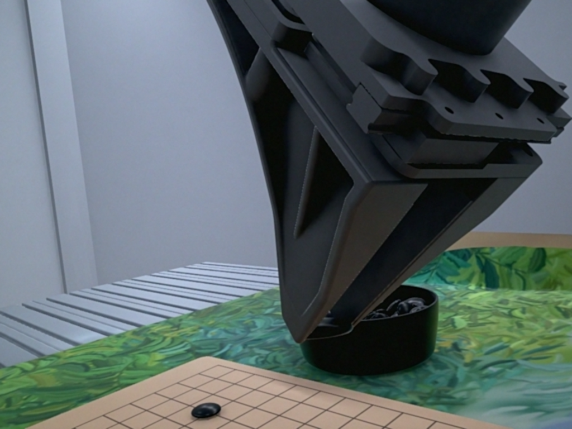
1. Please compare the point at (34, 399) and the point at (504, 398) and say which is nearer to the camera.
The point at (504, 398)
2. Is the point at (353, 257) further away from the camera than the point at (379, 115)? Answer yes or no.
Yes
3. Who's closer to the camera, the point at (409, 290) or the point at (104, 311)?
The point at (409, 290)
